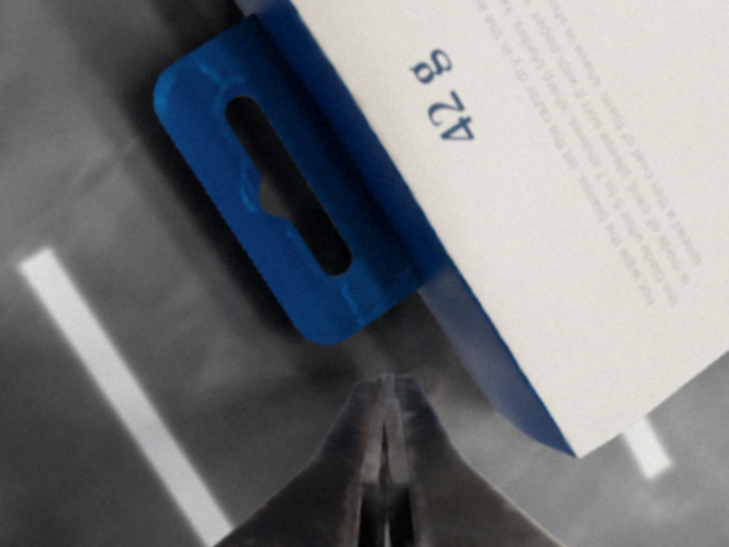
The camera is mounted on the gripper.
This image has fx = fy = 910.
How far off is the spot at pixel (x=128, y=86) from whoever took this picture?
148 mm
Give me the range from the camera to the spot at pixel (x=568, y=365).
135 mm
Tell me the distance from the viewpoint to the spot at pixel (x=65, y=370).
149 mm
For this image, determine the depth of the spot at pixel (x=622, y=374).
138 mm
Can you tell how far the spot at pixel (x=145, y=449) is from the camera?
153 mm
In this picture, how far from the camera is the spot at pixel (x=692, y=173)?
138 mm
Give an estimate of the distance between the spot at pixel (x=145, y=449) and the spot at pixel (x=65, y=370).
19 mm
